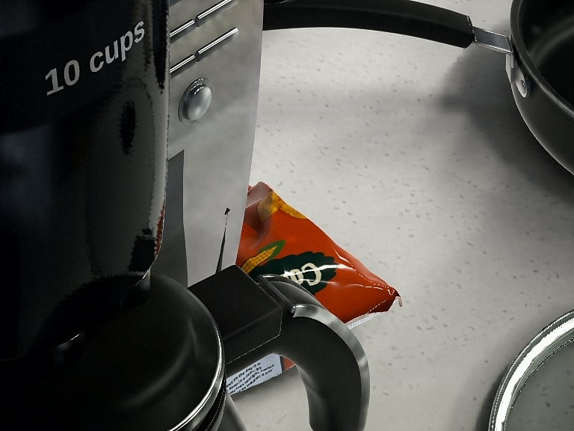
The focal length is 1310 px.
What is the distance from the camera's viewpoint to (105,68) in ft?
1.115

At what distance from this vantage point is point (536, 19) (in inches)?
36.78

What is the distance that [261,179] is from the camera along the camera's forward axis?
0.816 meters

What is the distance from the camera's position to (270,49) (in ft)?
3.024

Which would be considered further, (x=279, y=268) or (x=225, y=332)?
(x=279, y=268)

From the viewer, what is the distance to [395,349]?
0.717m

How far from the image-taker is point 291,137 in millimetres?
849

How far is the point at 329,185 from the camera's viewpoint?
81.6cm

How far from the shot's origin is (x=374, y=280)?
2.276 ft

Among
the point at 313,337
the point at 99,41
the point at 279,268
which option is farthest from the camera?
the point at 279,268

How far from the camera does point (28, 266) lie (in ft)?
1.183

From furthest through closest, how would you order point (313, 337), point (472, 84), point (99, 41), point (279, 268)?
point (472, 84) → point (279, 268) → point (313, 337) → point (99, 41)

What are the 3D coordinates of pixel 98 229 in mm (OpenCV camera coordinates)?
(-54, 4, 372)

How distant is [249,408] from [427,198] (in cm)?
20.5

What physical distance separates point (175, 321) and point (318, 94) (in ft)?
1.584

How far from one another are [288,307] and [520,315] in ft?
0.999

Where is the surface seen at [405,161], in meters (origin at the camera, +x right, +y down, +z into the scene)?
(0.076, -0.035, 0.840)

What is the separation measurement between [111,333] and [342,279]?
283 mm

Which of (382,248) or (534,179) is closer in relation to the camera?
(382,248)

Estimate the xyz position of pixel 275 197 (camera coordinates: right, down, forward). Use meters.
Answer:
(-0.006, -0.010, 0.706)

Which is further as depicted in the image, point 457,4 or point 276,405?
point 457,4

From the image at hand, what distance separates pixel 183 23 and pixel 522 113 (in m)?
0.473

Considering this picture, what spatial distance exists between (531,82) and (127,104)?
52.0cm
